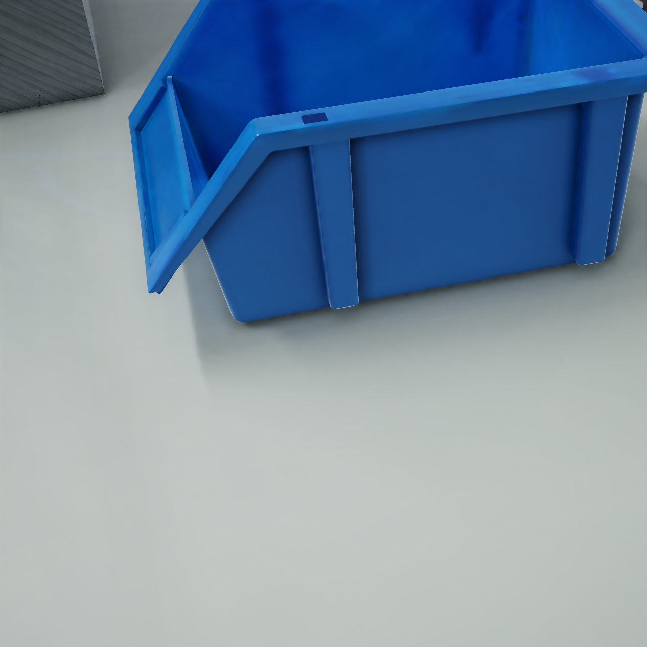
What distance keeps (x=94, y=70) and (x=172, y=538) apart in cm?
27.7

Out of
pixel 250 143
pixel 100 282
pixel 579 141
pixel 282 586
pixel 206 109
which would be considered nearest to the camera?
pixel 282 586

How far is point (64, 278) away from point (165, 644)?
0.168 meters

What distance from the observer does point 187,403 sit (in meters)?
0.329

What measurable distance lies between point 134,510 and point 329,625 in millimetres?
70

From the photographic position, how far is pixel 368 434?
0.313 m

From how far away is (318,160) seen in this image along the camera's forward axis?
308 mm

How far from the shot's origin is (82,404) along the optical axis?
33.2 cm

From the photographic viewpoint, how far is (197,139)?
0.417m

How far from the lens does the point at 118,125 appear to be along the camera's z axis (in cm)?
47.2

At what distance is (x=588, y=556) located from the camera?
0.895 feet

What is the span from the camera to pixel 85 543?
289mm

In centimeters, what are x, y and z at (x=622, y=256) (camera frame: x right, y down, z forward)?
(10.9, -2.4, 36.9)

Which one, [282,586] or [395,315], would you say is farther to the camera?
[395,315]

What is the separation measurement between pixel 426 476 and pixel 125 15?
0.371 m

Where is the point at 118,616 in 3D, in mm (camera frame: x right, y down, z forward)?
(-55, 78, 270)

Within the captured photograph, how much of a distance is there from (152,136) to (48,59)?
12.0 cm

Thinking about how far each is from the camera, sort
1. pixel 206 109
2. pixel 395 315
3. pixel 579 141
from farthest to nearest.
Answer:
pixel 206 109, pixel 395 315, pixel 579 141

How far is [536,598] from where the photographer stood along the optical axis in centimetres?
26.5

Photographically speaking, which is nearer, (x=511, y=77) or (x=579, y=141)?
(x=579, y=141)

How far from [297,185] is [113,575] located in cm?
13.0

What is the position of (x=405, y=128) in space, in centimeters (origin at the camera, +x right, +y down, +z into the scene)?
(2.5, -5.9, 30.6)

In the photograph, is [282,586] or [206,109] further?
[206,109]
